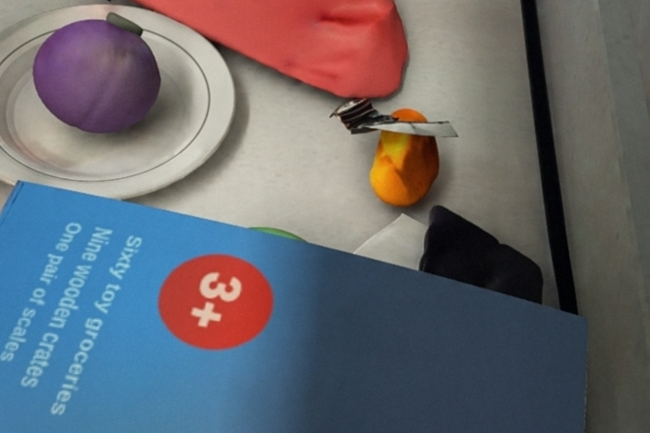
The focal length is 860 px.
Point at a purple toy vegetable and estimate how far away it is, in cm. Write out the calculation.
Pixel: (76, 85)
Endpoints: (40, 100), (152, 52)
Span in the image = √((152 − 40)² + (100 − 52)²) = 122 px
True span ≈ 6.7 cm
Depth = focal length × true span ÷ span in the image = 860 × 6.7 ÷ 122 = 47.2 cm
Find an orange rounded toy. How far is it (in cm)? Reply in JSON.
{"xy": [412, 175], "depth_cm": 49.2}
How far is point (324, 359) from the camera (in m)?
0.255
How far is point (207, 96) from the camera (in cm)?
52.2
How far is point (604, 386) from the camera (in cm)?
40.4
